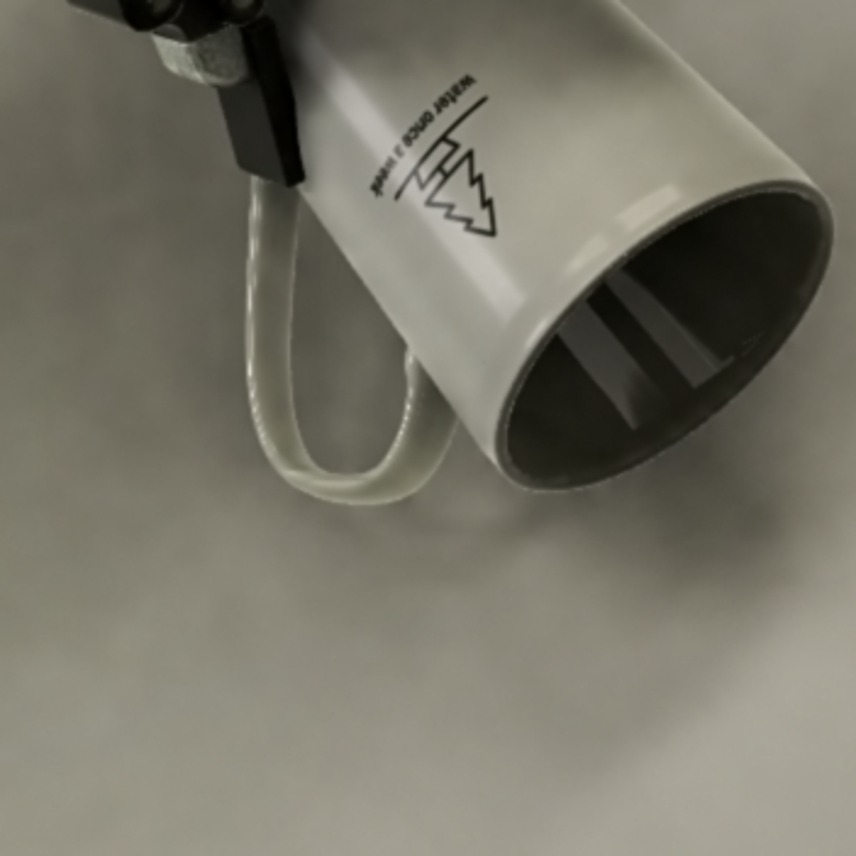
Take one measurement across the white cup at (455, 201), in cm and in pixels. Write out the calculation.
True size: about 11.7 cm
Opposite edges: (253, 420), (631, 12)
Apparent size = sqrt((631 - 253)^2 + (420 - 12)^2) = 556 px
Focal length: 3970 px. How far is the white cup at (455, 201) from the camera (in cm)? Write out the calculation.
Distance from the camera = focal length * true size / apparent size = 3970 * 11.7 / 556 = 83.5 cm
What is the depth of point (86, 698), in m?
0.82
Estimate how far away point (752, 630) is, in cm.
81.8
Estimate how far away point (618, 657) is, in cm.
81.8
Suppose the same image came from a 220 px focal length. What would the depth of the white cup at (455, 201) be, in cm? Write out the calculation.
Distance from the camera = focal length * true size / apparent size = 220 * 11.7 / 556 = 4.6 cm
